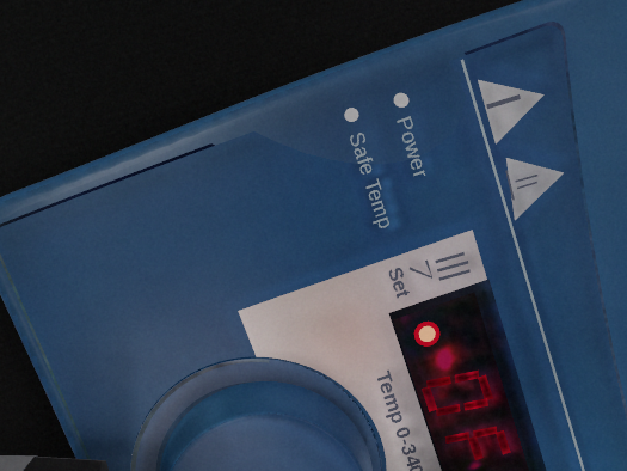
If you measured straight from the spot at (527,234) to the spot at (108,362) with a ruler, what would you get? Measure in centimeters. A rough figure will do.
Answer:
7 centimetres
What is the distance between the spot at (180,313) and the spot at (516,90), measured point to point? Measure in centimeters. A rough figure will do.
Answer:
6 centimetres
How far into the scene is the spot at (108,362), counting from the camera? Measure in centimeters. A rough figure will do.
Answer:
10 centimetres
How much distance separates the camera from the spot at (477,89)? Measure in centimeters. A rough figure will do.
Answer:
10 centimetres
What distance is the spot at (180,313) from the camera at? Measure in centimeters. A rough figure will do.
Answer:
10 centimetres
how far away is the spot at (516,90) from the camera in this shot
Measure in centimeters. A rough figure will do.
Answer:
10 centimetres
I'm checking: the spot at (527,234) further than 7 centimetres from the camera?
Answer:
Yes
